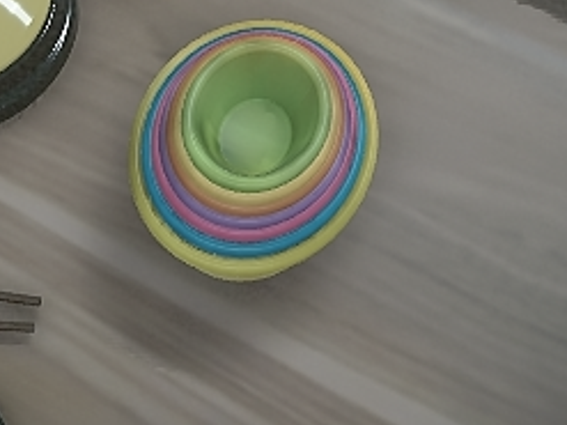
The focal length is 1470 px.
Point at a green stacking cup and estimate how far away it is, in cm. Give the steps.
Position in the image: (228, 136)
Endpoints: (181, 116), (332, 116)
Size in the image = 332 - 181 = 151 px
Actual size ≈ 5.2 cm
Depth = focal length * actual size / size in the image = 1470 * 5.2 / 151 = 50.6 cm
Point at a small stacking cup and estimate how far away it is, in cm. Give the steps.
Position in the image: (331, 141)
Endpoints: (172, 121), (339, 121)
Size in the image = 339 - 172 = 167 px
Actual size ≈ 5.7 cm
Depth = focal length * actual size / size in the image = 1470 * 5.7 / 167 = 50.2 cm
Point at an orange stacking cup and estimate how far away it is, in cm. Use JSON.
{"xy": [171, 145], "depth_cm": 50.0}
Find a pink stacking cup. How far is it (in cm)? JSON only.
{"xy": [249, 237], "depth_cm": 49.6}
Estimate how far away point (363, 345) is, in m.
0.532
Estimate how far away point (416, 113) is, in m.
0.577
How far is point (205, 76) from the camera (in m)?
0.506
